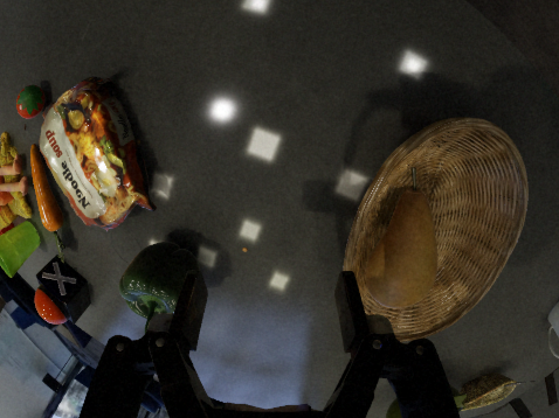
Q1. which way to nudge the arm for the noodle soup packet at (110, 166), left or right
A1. left

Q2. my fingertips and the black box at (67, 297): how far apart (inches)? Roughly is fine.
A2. 18

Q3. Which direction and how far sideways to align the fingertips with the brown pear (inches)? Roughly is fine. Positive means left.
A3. -4

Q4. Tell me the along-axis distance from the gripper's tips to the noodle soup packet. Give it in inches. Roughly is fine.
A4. 4

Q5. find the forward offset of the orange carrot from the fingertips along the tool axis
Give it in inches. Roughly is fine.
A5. 5

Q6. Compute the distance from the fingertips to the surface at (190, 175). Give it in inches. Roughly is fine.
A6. 5

